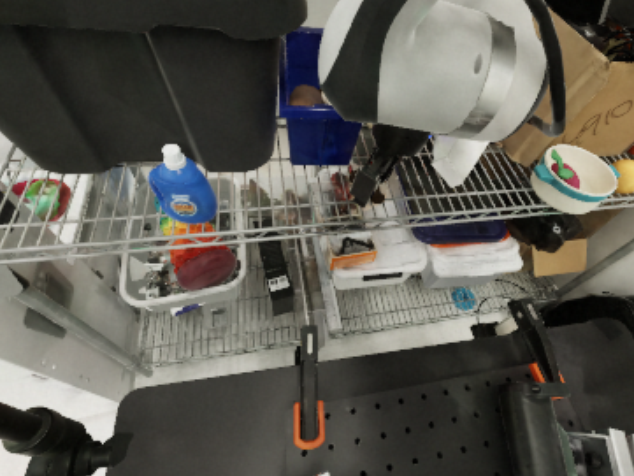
Which is farther from the spot the photo was taken from, the spot at pixel (93, 18) or the blue detergent bottle at (188, 185)? Return JSON.
Answer:
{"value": "blue detergent bottle at (188, 185)"}
I want the depth gap: how far behind the spot at pixel (295, 473) is the spot at pixel (132, 123)? [cm] A rough figure will do. Return JSON.
Answer:
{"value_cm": 17}
Tell me which of the spot at pixel (557, 111) and the spot at pixel (259, 32) is more distant from the lens. Return JSON.
Answer:
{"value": "spot at pixel (259, 32)"}
How much extra distance from the camera does the spot at pixel (32, 304) have compared with the spot at pixel (385, 134)? [cm] A rough figure will do. Return JSON.
Answer:
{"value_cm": 21}
How distant is the spot at pixel (93, 18) from the blue detergent bottle at (188, 185)? [cm] A rough figure will do. Return JSON.
Answer:
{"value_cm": 19}
